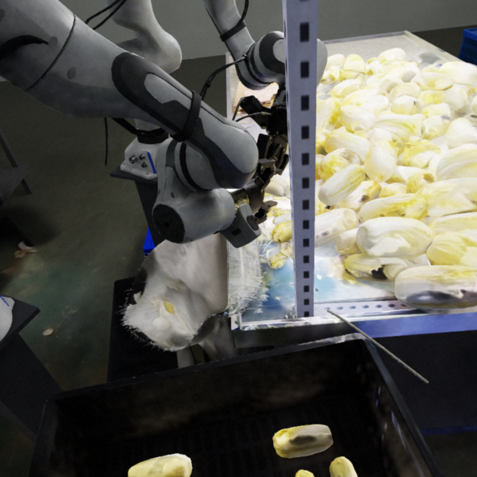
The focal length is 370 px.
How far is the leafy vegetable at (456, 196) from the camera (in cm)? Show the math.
Physical span: about 8.0 cm
Opposite edges: (454, 178), (459, 213)
Span in pixels = sqrt((459 - 454)^2 + (213 - 178)^2) = 35 px
Distance = focal length * physical span / span in pixels = 370 * 8.0 / 35 = 84.6 cm
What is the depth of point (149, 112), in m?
0.457
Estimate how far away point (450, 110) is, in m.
1.269
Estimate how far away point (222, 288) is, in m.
1.284
